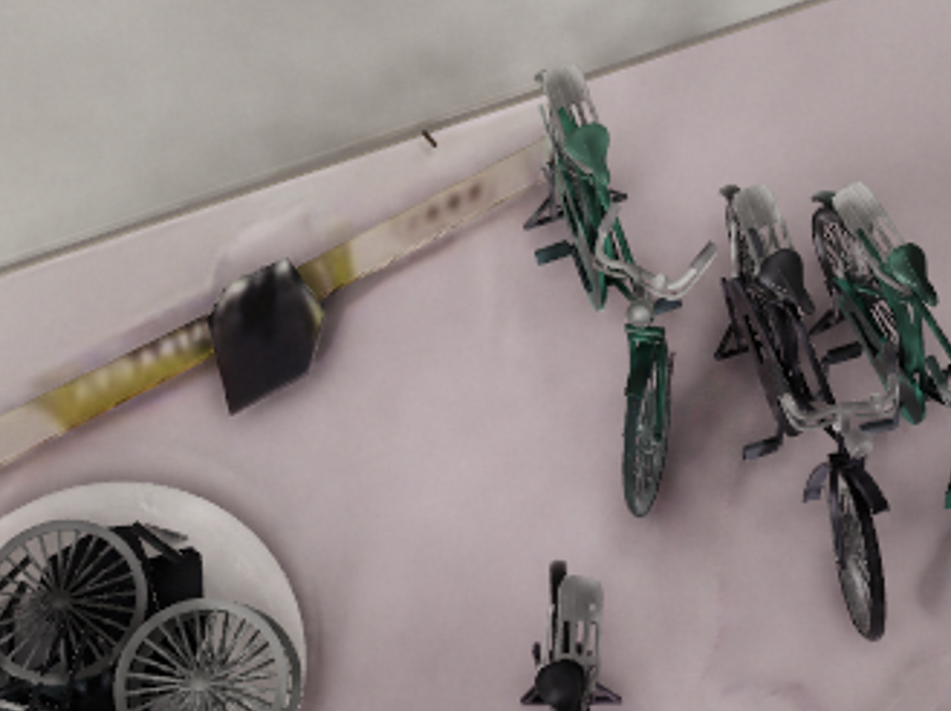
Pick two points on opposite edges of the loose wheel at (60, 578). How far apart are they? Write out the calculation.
Actual span ≈ 6.3 cm
Endpoints: (60, 520), (60, 684)
Span in pixels = 684 − 520 = 164 px
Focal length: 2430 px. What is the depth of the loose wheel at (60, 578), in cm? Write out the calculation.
Distance = focal length × actual span / span in pixels = 2430 × 6.3 / 164 = 93.3 cm
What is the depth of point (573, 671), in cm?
82.0
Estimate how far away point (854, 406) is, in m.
0.86
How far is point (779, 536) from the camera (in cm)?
94.4
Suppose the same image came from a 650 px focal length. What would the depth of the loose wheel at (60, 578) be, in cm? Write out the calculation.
Distance = focal length × actual span / span in pixels = 650 × 6.3 / 164 = 25.0 cm
